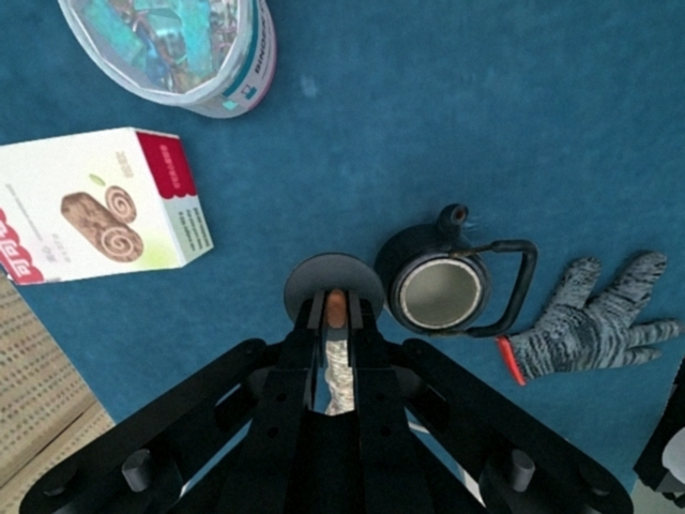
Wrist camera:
depth to the black teapot located at <440, 265> ... 22 centimeters
depth of the grey glove located at <553, 349> ... 25 centimeters
the clear round tub located at <234, 101> observed depth ... 16 centimeters
the spot at pixel <321, 312> camera depth ... 11 centimeters
straight-line distance the black teapot located at <440, 265> to the clear round tub located at <234, 101> ... 21 centimeters
greater camera distance (the spot at pixel <243, 401>, the spot at pixel <612, 324>) ... the spot at pixel <612, 324>
camera depth of the spot at pixel <134, 177> ... 17 centimeters
